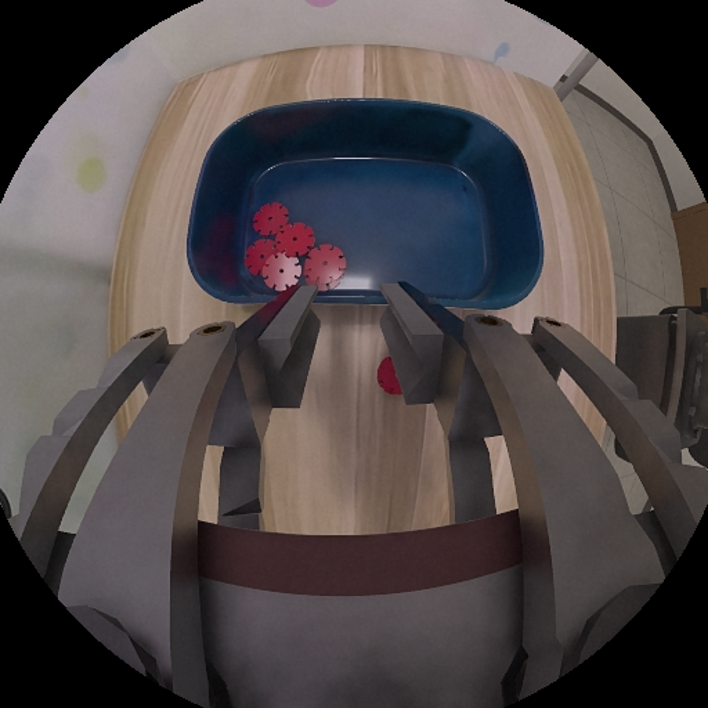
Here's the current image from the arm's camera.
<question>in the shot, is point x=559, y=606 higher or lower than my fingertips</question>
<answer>lower</answer>
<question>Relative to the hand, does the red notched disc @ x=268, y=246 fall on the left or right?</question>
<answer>left</answer>
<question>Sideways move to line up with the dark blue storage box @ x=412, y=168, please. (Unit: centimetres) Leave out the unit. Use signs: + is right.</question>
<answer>5.8</answer>
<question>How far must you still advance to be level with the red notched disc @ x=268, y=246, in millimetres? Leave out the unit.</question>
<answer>108</answer>
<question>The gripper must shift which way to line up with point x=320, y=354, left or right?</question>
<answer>left</answer>
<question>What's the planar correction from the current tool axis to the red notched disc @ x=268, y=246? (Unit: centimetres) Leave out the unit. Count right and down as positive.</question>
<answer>[-6.6, -2.4]</answer>
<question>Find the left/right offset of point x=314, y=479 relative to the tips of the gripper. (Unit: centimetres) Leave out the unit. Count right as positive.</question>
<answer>-3.3</answer>
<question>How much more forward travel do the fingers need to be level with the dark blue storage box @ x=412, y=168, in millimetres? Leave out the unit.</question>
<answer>132</answer>
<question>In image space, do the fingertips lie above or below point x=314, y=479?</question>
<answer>above</answer>
